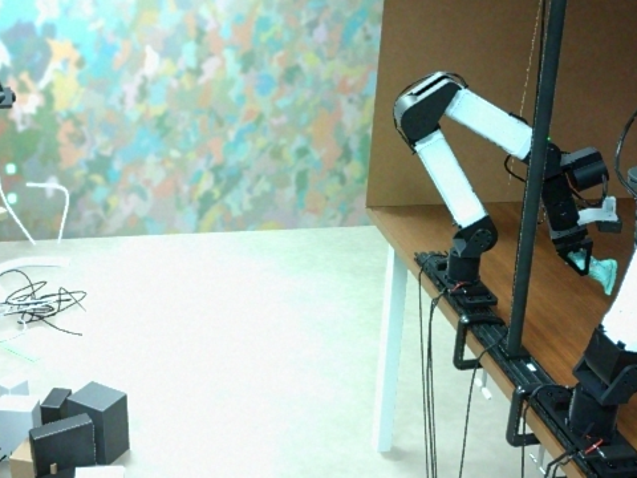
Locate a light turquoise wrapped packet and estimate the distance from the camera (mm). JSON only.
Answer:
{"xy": [609, 267], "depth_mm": 1585}

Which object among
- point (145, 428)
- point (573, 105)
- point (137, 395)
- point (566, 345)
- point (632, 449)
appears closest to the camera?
point (632, 449)

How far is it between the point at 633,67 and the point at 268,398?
57.05 inches

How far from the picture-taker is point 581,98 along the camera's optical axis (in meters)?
2.10

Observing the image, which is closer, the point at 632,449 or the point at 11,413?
the point at 632,449

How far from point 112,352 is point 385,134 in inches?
52.85

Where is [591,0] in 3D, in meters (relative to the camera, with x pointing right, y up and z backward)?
(0.672, 0.587, -1.985)

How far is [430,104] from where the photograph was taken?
1.41m

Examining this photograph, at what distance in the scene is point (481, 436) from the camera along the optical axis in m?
2.44

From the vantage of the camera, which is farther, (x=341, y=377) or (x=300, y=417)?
(x=341, y=377)

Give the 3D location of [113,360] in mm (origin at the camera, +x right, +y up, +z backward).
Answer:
(-696, -412, -2748)

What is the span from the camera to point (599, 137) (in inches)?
85.06

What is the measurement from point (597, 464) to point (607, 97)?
1.30 metres

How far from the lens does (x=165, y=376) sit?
267.0 centimetres

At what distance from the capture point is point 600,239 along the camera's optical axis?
6.428ft

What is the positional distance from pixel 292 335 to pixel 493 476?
3.159 ft

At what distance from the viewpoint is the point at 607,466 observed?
1064mm

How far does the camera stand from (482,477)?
2.26 meters
